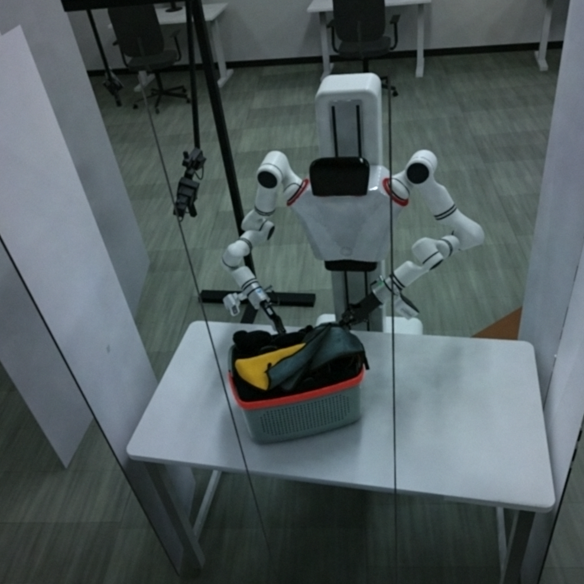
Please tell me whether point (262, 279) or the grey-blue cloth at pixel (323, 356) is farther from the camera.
Point (262, 279).
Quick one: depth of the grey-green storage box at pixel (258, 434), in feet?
About 5.5 feet.
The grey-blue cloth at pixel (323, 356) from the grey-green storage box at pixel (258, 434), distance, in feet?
About 1.0 feet.
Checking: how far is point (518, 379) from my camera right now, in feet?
About 5.8 feet.
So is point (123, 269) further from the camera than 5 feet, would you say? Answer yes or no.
Yes.
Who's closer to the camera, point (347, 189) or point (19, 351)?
Point (347, 189).
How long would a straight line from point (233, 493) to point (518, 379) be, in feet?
About 4.2 feet.
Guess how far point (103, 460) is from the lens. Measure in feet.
About 8.6 feet.
